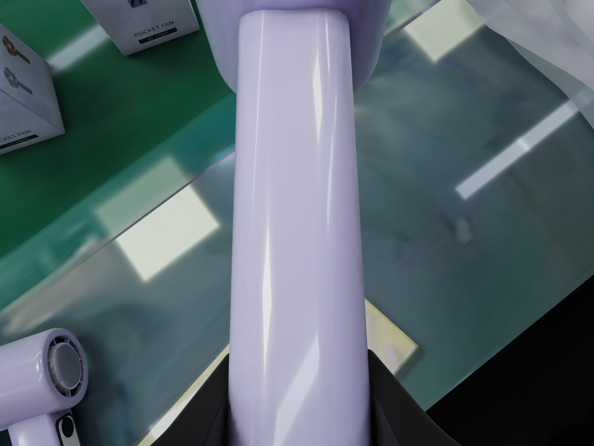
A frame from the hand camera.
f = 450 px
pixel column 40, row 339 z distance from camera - 30.3 cm
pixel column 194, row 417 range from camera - 7.5 cm
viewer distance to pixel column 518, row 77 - 36.7 cm
